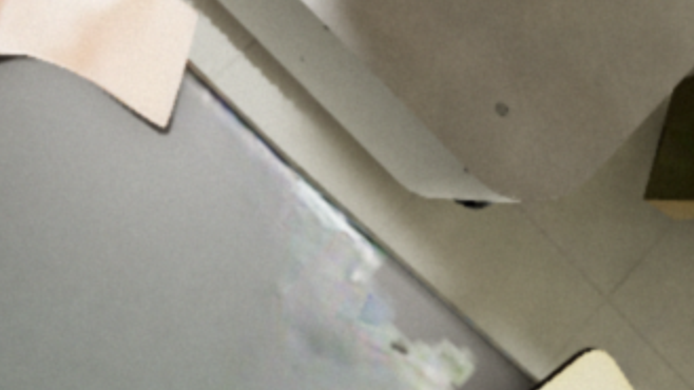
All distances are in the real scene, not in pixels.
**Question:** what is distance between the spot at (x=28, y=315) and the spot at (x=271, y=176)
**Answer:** 65 millimeters

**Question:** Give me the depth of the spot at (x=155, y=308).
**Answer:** 169 millimeters

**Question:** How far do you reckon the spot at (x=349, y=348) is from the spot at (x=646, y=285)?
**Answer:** 970 millimeters

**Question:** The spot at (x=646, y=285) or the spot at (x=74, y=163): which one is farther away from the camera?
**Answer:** The spot at (x=646, y=285)

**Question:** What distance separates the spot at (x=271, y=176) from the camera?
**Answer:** 174 millimeters

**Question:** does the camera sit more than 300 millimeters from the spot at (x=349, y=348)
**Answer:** No

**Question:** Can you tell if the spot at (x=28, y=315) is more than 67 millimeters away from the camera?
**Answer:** Yes

